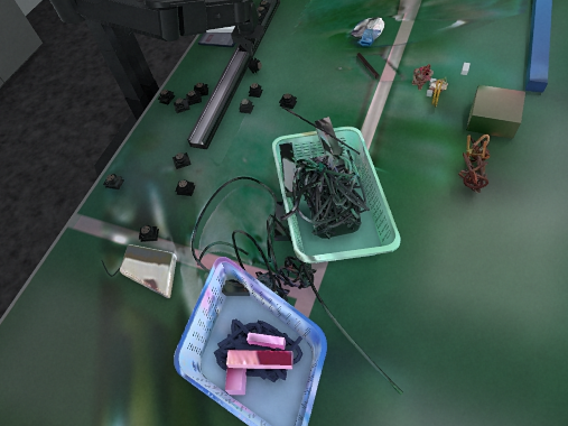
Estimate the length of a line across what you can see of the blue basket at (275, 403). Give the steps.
Actual size ≈ 36.0 cm
Opposite edges: (194, 309), (314, 397)
Size in pixels = √((314 − 194)² + (397 − 309)²) = 149 px
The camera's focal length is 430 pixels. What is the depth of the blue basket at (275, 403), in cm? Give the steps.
Distance = focal length × actual size ÷ size in pixels = 430 × 36.0 ÷ 149 = 103.9 cm
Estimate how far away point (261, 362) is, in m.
0.993
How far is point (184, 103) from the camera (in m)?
1.569
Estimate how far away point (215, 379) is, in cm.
106.5
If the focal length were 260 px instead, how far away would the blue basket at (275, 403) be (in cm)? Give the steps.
Distance = focal length × actual size ÷ size in pixels = 260 × 36.0 ÷ 149 = 62.8 cm
